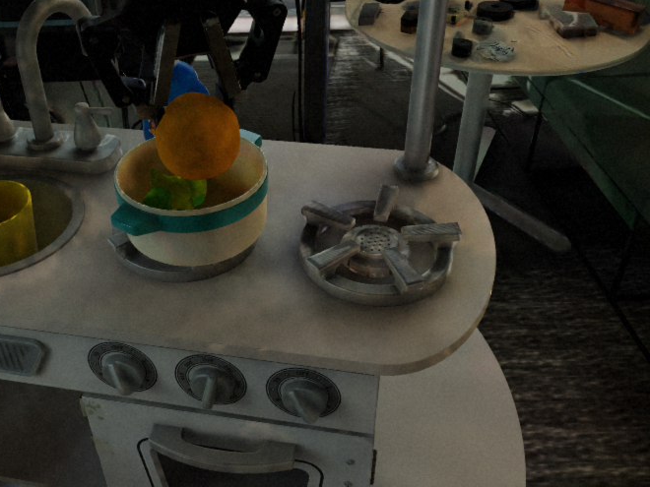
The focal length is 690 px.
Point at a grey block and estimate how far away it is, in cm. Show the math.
Pixel: (563, 23)
Edge pixels: (548, 23), (597, 27)
Size in the image = √((597 - 548)² + (27 - 23)²) = 49 px
True size ≈ 14.5 cm
Depth = focal length × true size / size in the image = 690 × 14.5 / 49 = 204.2 cm
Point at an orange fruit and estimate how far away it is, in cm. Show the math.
Pixel: (197, 154)
Edge pixels: (197, 92), (197, 179)
Size in the image = 179 - 92 = 87 px
True size ≈ 6.2 cm
Depth = focal length × true size / size in the image = 690 × 6.2 / 87 = 49.2 cm
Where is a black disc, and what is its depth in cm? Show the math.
Pixel: (498, 13)
Edge pixels: (476, 11), (511, 11)
Size in the image = 511 - 476 = 35 px
True size ≈ 10.9 cm
Depth = focal length × true size / size in the image = 690 × 10.9 / 35 = 214.9 cm
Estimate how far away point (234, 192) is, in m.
0.623
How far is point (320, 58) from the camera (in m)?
2.358
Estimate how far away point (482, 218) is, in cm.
63.1
